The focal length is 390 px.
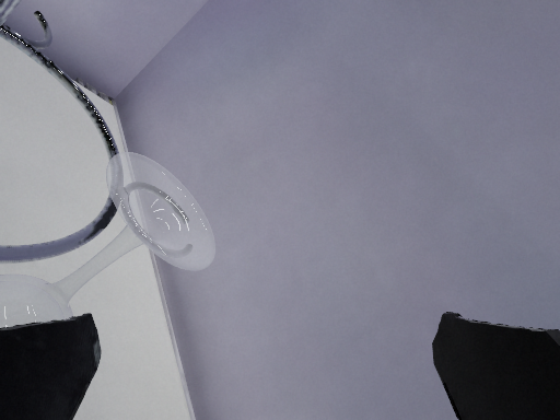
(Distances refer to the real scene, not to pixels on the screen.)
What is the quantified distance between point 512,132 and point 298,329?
0.299 m

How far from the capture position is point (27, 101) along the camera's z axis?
58.3 centimetres

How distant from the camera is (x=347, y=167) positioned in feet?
1.551

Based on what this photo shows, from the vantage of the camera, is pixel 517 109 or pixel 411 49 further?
pixel 411 49

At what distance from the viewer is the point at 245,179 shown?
558mm

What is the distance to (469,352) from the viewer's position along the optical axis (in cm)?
8.3

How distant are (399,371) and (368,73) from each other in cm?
35.6

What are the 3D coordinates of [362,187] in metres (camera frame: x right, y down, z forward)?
(0.096, -0.026, 0.452)

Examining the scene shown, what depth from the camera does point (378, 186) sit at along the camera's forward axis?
44.1 cm

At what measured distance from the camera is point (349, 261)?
0.429m

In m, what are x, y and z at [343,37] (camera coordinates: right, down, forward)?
(0.090, -0.243, 0.551)

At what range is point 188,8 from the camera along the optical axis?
787 millimetres

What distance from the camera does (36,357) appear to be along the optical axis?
0.074m

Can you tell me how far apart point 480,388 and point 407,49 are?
48.4cm

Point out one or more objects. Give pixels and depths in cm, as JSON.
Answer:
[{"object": "silver wine glass rack", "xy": [16, 39], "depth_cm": 19.7}, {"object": "clear wine glass", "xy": [146, 199], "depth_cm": 19.1}]

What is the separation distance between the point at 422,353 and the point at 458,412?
0.298 m

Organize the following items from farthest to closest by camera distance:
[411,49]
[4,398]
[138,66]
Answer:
[138,66] > [411,49] > [4,398]

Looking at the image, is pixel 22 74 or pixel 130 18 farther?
pixel 130 18
